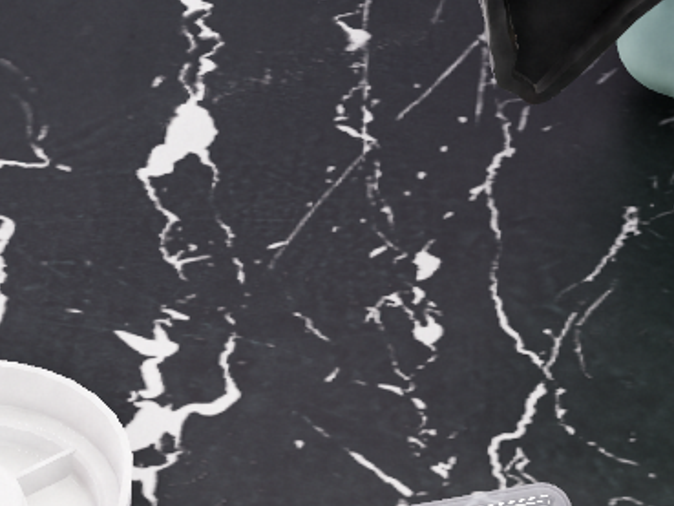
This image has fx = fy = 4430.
What is the true 3D distance from point (293, 382) to point (190, 220)? No need to be exact.
Answer: roughly 6 centimetres
Estimate the distance that separates point (492, 430) and point (355, 391). No need to be exact.
Answer: roughly 3 centimetres
Checking: how far is point (607, 415) from my camera right now? No need to be exact.
Answer: roughly 89 centimetres
Depth estimate for point (492, 430), please. No need to be exact.
Answer: roughly 89 centimetres
depth of point (11, 63)
No need to be exact.
Answer: roughly 99 centimetres
Let me check the distance from point (11, 63) to point (402, 309). No need to be exact.
Answer: roughly 12 centimetres
Depth to point (293, 382), please. No need to be exact.
Answer: roughly 90 centimetres
How far away does point (402, 309) sit from the point where this was shot? No need to be exact.
Answer: roughly 92 centimetres
